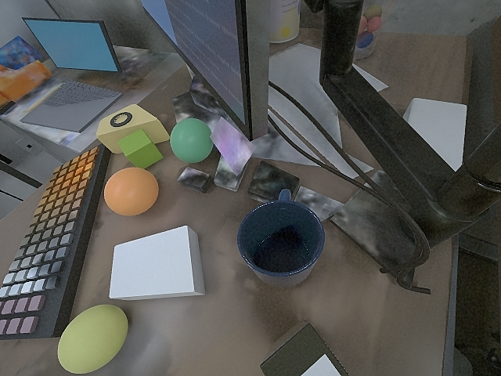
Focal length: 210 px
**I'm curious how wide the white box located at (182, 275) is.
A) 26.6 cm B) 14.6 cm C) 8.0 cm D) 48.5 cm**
C

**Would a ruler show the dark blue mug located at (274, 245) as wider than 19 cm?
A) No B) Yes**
A

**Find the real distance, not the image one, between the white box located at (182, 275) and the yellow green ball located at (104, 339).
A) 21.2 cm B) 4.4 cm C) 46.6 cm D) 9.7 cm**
D

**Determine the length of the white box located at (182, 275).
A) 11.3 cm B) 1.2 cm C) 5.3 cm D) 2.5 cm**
A

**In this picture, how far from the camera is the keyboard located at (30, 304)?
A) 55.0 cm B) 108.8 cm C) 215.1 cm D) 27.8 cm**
D

